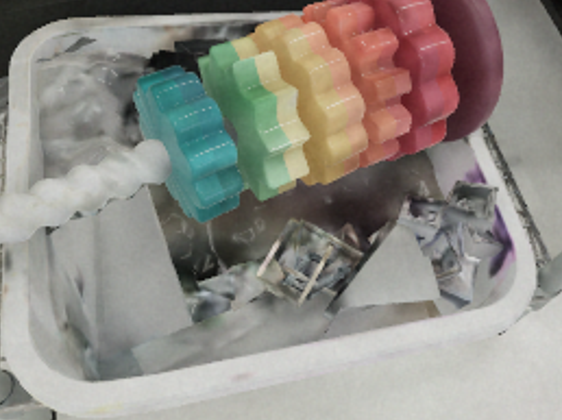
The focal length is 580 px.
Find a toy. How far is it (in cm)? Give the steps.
Pixel: (260, 81)
Opposite edges: (232, 41), (288, 189)
Apparent size = sqrt((288 - 232)^2 + (189 - 41)^2) = 158 px
Real size: about 10.7 cm
Depth = focal length * real size / apparent size = 580 * 10.7 / 158 = 39.3 cm
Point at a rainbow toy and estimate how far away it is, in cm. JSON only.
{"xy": [142, 164], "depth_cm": 35.6}
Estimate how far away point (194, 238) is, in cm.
44.1
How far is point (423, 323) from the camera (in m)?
0.39
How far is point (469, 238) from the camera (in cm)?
42.8
